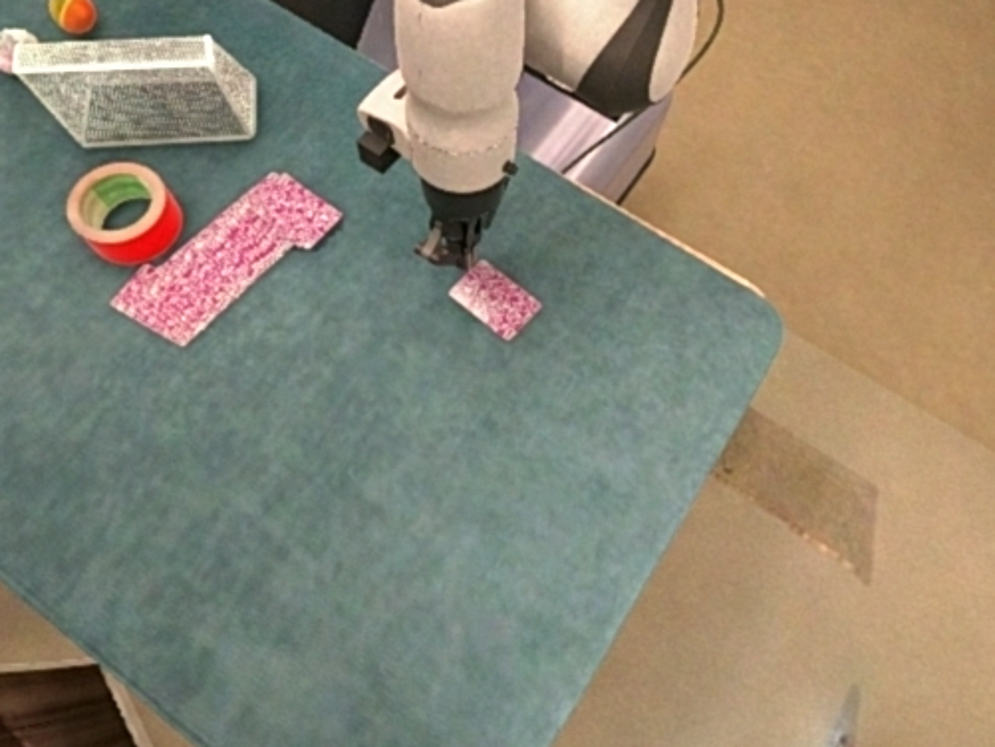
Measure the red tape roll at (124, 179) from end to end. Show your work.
Physical size ≈ 9.9 cm
Opposite edges: (92, 246), (159, 179)
Size in pixels = √((159 − 92)² + (246 − 179)²) = 95 px
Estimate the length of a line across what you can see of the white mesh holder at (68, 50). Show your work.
Physical size ≈ 12.2 cm
Opposite edges: (133, 40), (138, 144)
Size in pixels = √((138 − 133)² + (144 − 40)²) = 104 px
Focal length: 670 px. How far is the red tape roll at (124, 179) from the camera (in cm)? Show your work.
Depth = focal length × physical size ÷ size in pixels = 670 × 9.9 ÷ 95 = 69.8 cm
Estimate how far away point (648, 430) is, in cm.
69.5
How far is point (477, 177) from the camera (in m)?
0.529
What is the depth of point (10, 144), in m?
0.782
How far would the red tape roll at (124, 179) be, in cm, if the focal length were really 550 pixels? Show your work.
Depth = focal length × physical size ÷ size in pixels = 550 × 9.9 ÷ 95 = 57.3 cm
